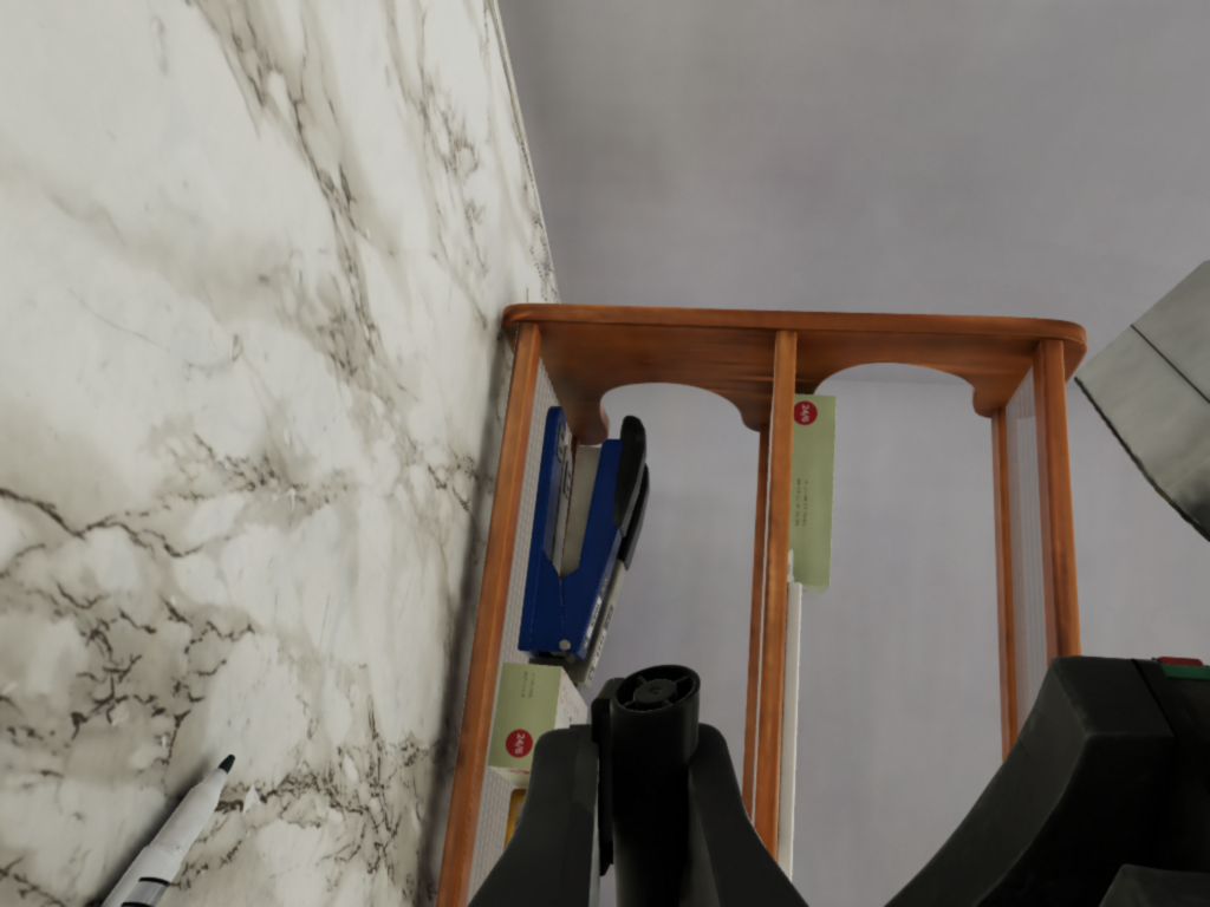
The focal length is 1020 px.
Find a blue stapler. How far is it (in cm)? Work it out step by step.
Position in the image: (593, 517)
Endpoints: (568, 661), (594, 447)
Size in pixels = √((594 - 568)² + (661 - 447)²) = 216 px
Physical size ≈ 12.8 cm
Distance from the camera = focal length × physical size / size in pixels = 1020 × 12.8 / 216 = 60.4 cm
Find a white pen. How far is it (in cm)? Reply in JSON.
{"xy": [189, 822], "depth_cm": 25.4}
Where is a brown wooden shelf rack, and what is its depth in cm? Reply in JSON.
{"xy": [566, 347], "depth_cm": 57.9}
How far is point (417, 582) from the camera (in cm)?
44.8
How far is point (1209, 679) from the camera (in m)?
0.150
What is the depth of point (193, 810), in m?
0.257
